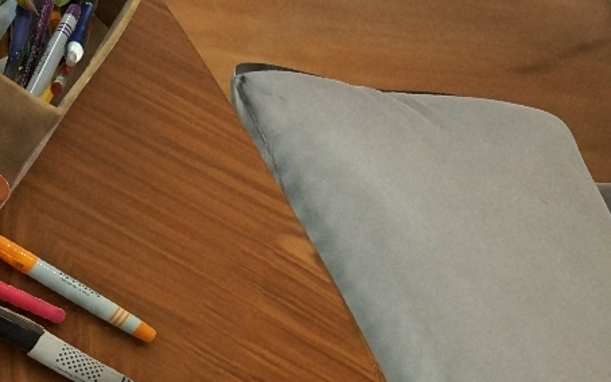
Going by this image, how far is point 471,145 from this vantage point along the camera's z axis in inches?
114.48

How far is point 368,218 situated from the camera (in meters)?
2.768

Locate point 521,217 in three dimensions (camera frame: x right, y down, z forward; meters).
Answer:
(0.171, 0.021, 2.870)

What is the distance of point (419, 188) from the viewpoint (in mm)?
2814

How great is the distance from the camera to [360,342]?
2.337m

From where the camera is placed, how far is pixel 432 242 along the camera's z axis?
2.782 m

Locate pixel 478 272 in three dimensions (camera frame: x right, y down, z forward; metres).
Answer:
(0.133, 0.063, 2.791)

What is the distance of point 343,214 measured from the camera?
9.073 feet

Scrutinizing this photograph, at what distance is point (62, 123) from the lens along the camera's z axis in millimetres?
2332

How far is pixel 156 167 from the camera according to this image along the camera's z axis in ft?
7.707

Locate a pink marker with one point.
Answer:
(55, 312)
